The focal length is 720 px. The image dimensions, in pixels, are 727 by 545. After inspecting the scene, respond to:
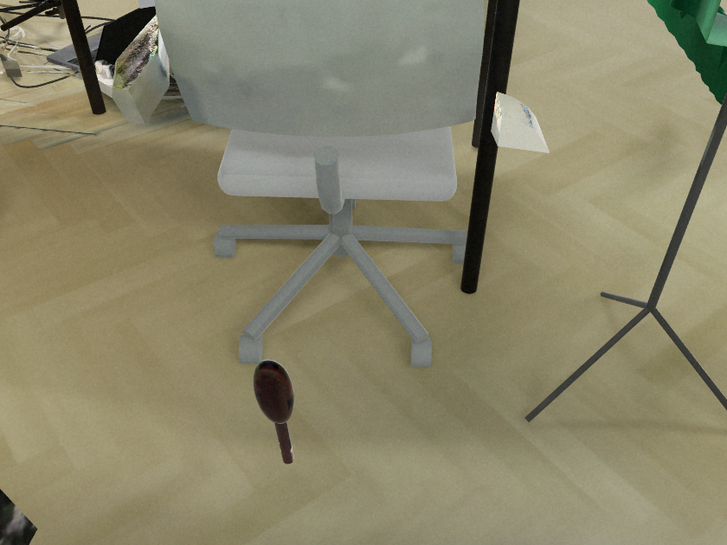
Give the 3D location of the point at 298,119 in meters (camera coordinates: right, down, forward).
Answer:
(-0.096, -0.228, 1.086)

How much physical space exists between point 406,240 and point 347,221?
6.45 inches

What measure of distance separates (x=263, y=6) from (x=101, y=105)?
1.51m

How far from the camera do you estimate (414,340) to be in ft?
4.77

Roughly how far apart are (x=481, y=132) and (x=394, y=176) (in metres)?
0.25

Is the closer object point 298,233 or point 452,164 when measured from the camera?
point 452,164

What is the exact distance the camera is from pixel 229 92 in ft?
3.52

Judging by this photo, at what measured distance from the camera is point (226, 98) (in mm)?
1086

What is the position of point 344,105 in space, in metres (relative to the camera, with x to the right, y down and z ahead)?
(-0.027, -0.241, 1.050)

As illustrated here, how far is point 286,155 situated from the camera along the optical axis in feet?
4.20

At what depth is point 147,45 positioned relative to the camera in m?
1.04

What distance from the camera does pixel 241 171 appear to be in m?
1.25

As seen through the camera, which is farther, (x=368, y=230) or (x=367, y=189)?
(x=368, y=230)

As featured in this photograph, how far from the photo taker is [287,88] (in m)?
1.03

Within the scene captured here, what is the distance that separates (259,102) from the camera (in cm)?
107.2

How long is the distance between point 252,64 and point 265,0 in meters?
0.12

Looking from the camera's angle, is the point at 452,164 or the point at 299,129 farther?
the point at 452,164
